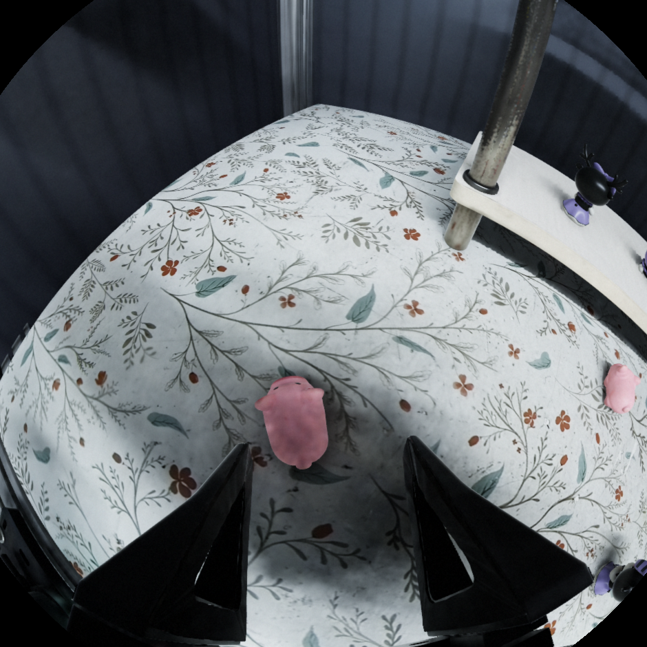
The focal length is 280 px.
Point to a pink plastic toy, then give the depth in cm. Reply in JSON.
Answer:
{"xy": [306, 418], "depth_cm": 12.1}

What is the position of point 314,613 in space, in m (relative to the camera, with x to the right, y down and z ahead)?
(-0.006, 0.153, 0.088)

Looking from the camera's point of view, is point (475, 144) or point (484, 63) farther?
point (484, 63)

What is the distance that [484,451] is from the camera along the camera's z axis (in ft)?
0.440

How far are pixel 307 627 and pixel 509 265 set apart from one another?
0.310 metres

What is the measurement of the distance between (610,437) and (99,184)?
0.611 m

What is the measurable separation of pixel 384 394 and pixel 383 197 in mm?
193

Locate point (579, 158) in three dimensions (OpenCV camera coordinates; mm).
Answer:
(459, -300, 279)

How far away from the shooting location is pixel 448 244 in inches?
8.52

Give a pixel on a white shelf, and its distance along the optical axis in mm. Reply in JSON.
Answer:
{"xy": [509, 188], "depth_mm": 168}

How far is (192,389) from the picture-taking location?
153 millimetres

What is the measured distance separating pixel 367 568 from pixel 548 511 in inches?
4.91

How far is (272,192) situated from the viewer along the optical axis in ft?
0.831

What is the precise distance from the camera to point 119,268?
0.205 meters

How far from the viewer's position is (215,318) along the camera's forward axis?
0.587 feet

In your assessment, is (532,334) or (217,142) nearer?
(532,334)

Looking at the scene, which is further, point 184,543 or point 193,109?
point 193,109

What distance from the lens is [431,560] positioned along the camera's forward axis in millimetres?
63

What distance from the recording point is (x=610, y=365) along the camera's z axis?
0.158 metres
